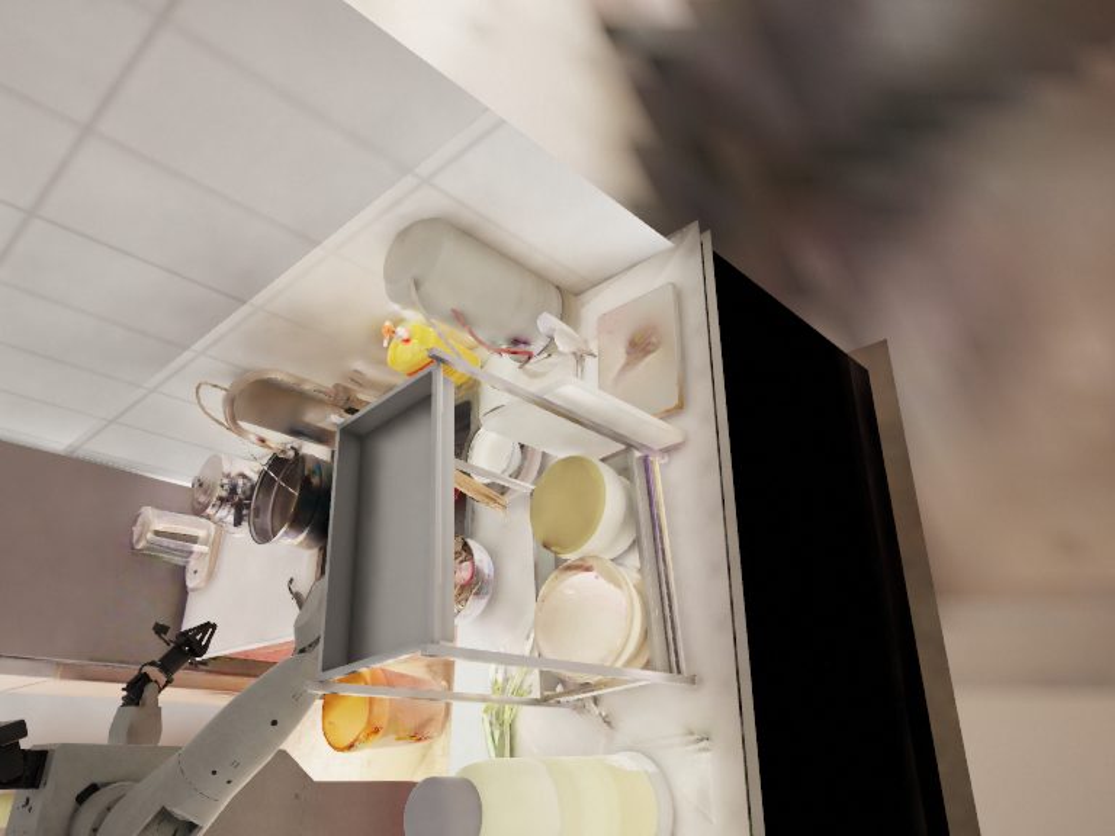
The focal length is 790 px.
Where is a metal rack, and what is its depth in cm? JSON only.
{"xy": [401, 536], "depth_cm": 106.5}
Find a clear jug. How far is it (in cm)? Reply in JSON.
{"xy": [193, 539], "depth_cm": 257.5}
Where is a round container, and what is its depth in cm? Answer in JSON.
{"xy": [594, 508], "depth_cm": 124.3}
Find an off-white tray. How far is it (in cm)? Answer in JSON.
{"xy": [640, 370], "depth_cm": 148.5}
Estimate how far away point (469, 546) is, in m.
1.585
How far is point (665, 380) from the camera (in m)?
1.433
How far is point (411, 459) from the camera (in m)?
1.104
